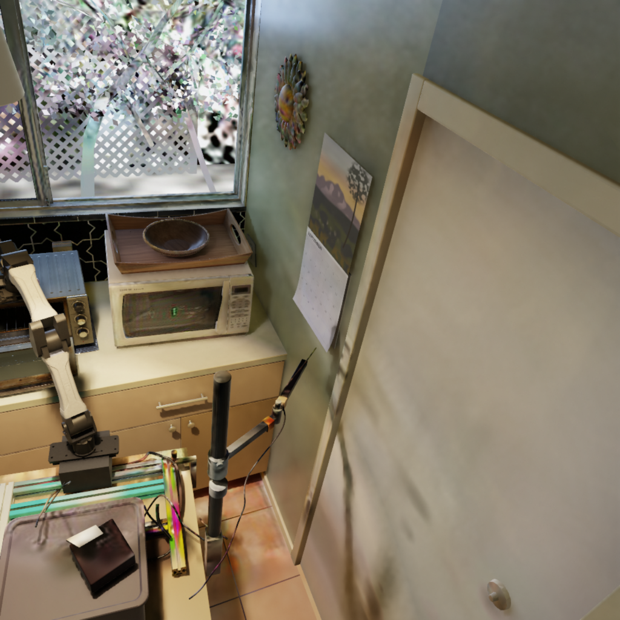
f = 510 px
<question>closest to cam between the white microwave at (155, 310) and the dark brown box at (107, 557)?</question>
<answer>The dark brown box.</answer>
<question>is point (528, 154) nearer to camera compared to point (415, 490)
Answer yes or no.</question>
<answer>Yes.</answer>
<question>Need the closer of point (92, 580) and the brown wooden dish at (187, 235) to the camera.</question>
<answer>Point (92, 580).</answer>
